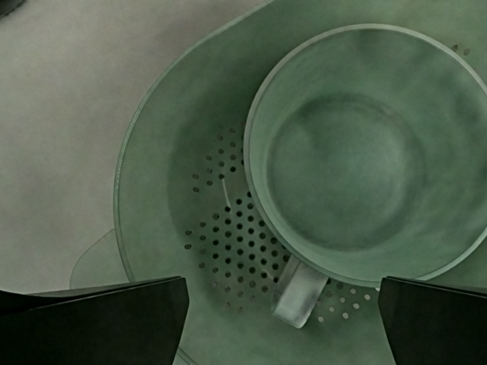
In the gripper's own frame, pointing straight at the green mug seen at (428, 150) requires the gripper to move down.
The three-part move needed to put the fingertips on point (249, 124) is 0.6in left, 0.8in up and 3.2in forward.
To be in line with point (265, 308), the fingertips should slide 0.4in left.
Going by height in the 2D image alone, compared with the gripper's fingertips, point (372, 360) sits lower.
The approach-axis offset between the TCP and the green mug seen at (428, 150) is 5.5in.
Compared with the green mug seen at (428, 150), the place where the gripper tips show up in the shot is lower.
